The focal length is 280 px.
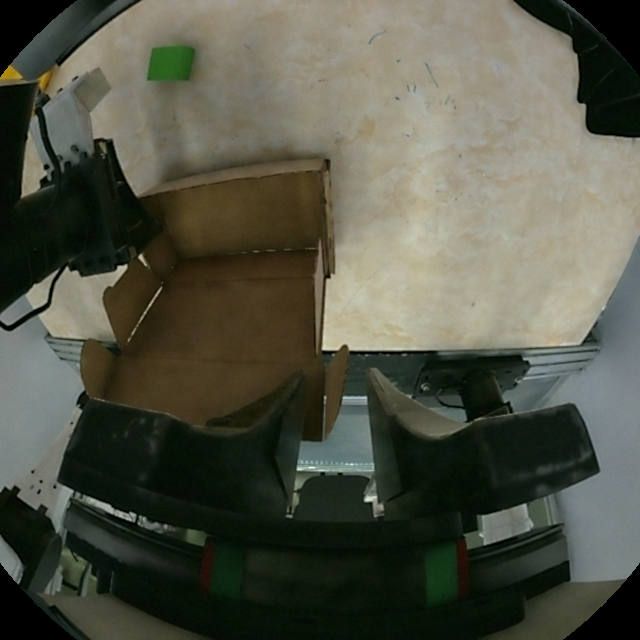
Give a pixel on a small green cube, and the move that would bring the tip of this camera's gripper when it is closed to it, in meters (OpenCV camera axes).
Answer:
[181, 62], offset (-0.119, -0.230, -0.007)

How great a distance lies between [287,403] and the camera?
0.104 meters

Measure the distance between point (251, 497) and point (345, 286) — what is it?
26.2 centimetres

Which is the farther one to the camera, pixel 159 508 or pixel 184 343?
pixel 184 343

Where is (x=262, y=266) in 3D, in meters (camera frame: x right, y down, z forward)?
(-0.055, -0.051, 0.259)

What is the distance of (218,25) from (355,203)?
0.214 m

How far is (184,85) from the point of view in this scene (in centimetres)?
16.1

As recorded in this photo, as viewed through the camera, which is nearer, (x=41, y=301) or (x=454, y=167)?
(x=454, y=167)

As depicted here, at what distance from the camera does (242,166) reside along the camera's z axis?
21.9 cm

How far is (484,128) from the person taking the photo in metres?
0.174

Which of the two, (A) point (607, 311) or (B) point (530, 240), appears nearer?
(B) point (530, 240)

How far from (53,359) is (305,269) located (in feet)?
2.387

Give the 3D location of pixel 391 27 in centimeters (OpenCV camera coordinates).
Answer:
(5.7, -23.1, 12.5)

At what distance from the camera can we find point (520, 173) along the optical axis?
195 millimetres

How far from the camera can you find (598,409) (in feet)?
1.092

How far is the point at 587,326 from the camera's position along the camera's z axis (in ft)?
1.039

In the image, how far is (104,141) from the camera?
0.121 meters

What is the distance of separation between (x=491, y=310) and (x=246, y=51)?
390mm
